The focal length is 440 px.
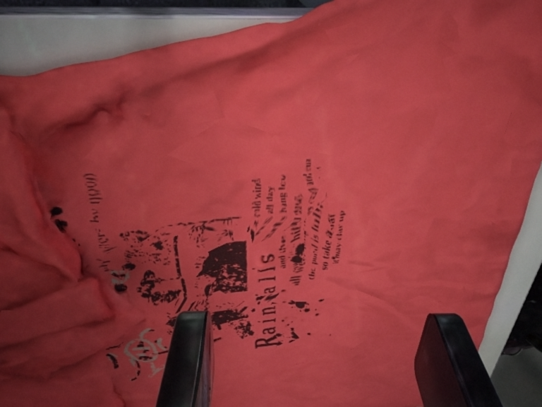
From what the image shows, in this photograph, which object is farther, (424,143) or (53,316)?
(53,316)

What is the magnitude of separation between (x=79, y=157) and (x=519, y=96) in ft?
0.926

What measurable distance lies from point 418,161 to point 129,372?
289mm

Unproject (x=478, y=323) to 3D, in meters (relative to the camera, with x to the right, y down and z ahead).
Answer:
(0.190, 0.110, 0.402)

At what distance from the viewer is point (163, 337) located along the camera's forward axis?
355 millimetres

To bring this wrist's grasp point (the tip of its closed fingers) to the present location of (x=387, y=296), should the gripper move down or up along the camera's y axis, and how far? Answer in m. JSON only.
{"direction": "down", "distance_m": 0.047}

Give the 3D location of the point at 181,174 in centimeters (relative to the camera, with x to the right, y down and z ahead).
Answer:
(-5.7, -1.8, 28.0)

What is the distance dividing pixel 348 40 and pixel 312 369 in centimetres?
29.0

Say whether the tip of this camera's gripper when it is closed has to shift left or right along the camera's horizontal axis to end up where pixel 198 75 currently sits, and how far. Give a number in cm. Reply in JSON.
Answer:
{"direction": "left", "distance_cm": 5.1}

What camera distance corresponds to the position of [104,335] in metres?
0.340

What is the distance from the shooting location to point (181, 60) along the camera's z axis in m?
0.242

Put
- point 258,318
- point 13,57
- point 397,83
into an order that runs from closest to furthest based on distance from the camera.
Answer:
point 13,57, point 397,83, point 258,318

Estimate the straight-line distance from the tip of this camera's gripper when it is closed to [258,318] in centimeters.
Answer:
26.2

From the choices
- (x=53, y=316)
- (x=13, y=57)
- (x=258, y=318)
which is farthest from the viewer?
(x=258, y=318)

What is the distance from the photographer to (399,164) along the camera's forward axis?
30.1cm

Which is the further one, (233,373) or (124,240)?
(233,373)

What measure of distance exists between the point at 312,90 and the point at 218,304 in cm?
18.0

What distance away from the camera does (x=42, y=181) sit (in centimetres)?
26.6

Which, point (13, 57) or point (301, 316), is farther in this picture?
point (301, 316)

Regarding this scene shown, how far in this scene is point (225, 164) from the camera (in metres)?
0.281

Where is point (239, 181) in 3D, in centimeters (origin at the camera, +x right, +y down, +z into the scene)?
(-2.1, -1.5, 28.9)

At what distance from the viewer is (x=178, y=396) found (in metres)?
0.080

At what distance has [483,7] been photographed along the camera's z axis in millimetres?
253

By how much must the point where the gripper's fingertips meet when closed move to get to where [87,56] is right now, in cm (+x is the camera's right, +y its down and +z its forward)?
(-11.1, -11.1, 13.4)

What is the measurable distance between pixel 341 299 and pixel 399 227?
0.257ft

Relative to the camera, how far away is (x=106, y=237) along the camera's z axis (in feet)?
0.977

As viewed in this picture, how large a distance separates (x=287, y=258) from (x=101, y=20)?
199 mm
